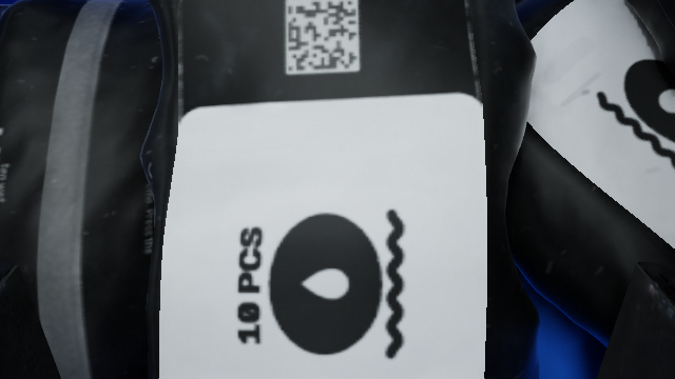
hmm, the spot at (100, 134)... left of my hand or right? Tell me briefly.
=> Left, that's it.
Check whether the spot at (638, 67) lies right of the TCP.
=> yes
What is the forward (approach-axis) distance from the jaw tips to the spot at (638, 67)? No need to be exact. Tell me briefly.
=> Close to 2 centimeters.
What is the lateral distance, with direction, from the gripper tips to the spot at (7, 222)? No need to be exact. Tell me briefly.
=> It comes to 7 centimeters left.
